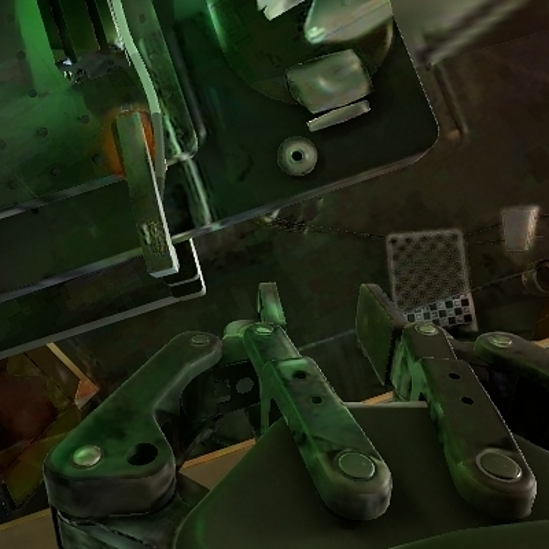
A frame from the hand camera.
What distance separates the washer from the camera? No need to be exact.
28 cm.
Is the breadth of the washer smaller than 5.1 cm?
Yep.
